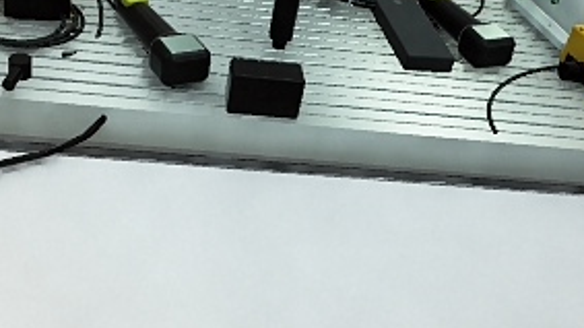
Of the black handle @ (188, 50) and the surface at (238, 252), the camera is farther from the black handle @ (188, 50).
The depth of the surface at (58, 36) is 80.7 cm.
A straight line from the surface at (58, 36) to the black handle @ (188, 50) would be 14.3 cm long.
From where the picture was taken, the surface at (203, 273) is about 64.2 cm away.
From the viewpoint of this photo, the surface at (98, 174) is 71.2 cm away.
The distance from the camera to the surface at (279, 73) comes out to 76.3 cm.
